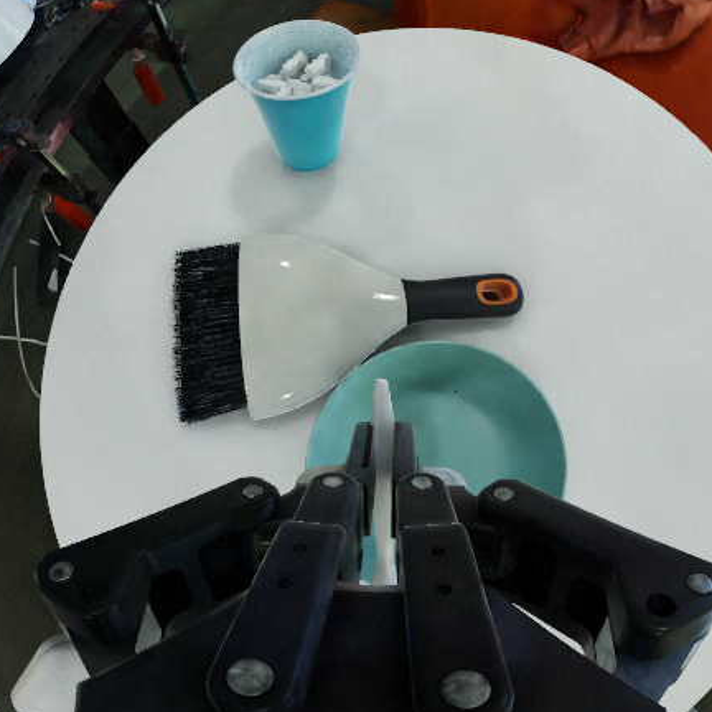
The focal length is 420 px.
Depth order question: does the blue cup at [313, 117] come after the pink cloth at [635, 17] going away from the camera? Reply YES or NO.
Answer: NO
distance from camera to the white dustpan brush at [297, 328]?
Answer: around 0.299 m
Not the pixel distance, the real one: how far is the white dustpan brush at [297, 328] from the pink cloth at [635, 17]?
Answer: around 1.021 m
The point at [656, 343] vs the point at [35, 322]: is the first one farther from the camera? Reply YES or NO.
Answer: NO
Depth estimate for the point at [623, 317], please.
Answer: around 0.335 m
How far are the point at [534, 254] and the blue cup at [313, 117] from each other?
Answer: around 0.223 m
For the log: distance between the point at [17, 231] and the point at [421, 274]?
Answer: around 1.607 m
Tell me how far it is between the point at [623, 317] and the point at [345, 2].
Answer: around 1.802 m
